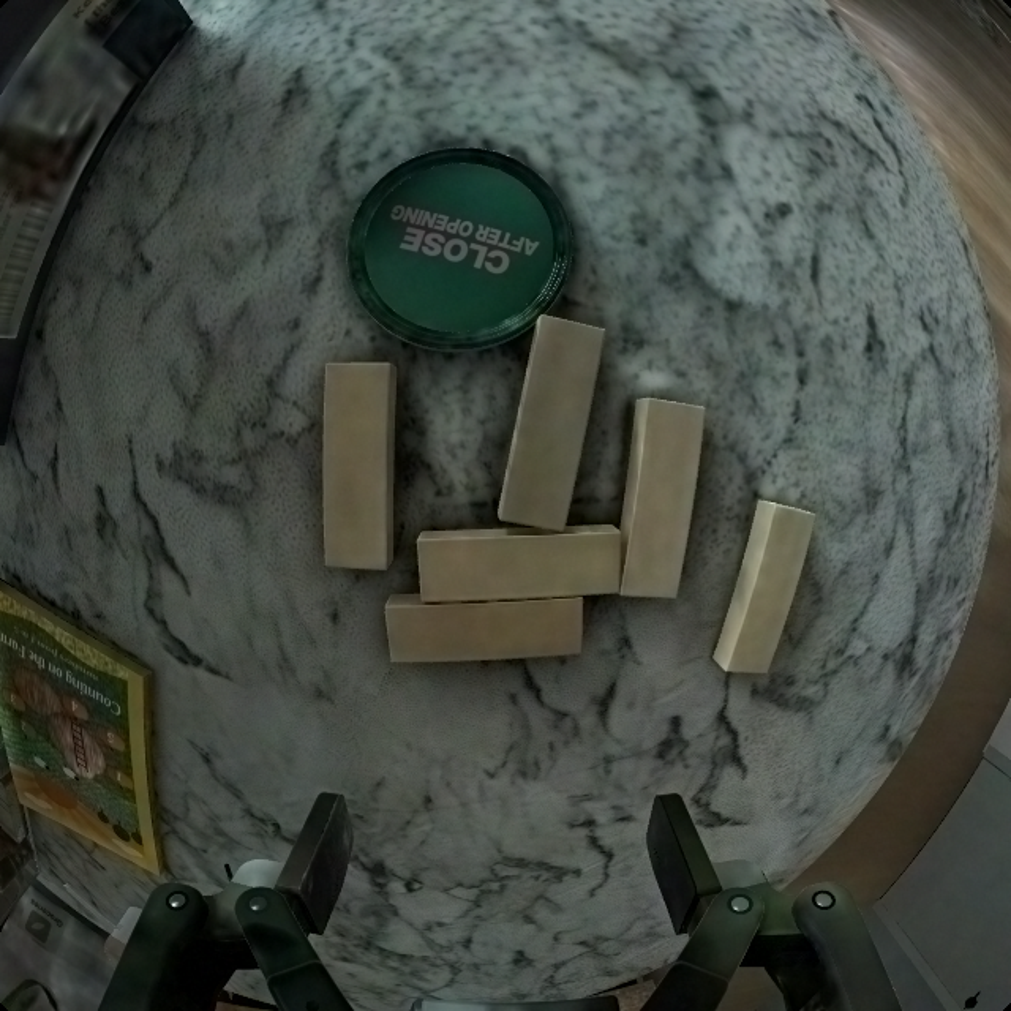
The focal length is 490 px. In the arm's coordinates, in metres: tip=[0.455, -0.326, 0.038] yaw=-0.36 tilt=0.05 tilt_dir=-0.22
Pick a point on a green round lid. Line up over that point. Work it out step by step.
Green round lid: at (457, 239)
Going straight down, the gripper lands at: (494, 678)
Offset right in the image: about -0.013 m
Offset up in the image: about 0.178 m
Image right, in the arm's axes = (cos(yaw), sin(yaw)) = (cos(-0.36), sin(-0.36)) = (0.936, -0.352)
Image up, in the arm's axes = (-sin(yaw), cos(yaw)) = (0.352, 0.936)
Move = offset right * image right + offset up * image up = -0.013 * (0.936, -0.352) + 0.178 * (0.352, 0.936) = (0.050, 0.171) m
New position = tip + move = (0.455, -0.326) + (0.050, 0.171) = (0.505, -0.155) m
Length of the move = sqrt(0.050^2 + 0.171^2) = 0.178 m
Lined up before the move (within 0.02 m)? 0.178 >= 0.02, so no
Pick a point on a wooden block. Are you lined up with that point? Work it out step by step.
Wooden block: at (661, 468)
Going straight down, the gripper lands at: (494, 678)
Offset right in the image: about 0.062 m
Offset up in the image: about 0.091 m
Image right, in the arm's axes = (cos(yaw), sin(yaw)) = (cos(-0.36), sin(-0.36)) = (0.936, -0.352)
Image up, in the arm's axes = (-sin(yaw), cos(yaw)) = (0.352, 0.936)
Move = offset right * image right + offset up * image up = 0.062 * (0.936, -0.352) + 0.091 * (0.352, 0.936) = (0.090, 0.063) m
New position = tip + move = (0.455, -0.326) + (0.090, 0.063) = (0.545, -0.263) m
Length of the move = sqrt(0.090^2 + 0.063^2) = 0.110 m
Lined up (within 0.02 m)? 0.110 >= 0.02, so no
